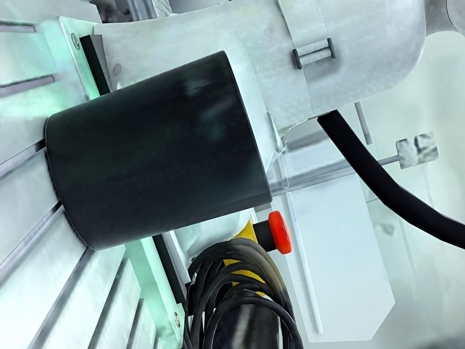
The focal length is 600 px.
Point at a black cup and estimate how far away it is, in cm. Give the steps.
Pixel: (166, 162)
Edges: (56, 188), (250, 125)
Apparent span = sqrt((250 - 56)**2 + (188 - 125)**2) = 204 px
Actual span ~ 10.0 cm
Distance from the camera = focal length * actual span / apparent span = 600 * 10.0 / 204 = 29.4 cm
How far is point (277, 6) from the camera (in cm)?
45.1
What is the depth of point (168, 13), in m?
1.538
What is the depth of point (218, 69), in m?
0.300
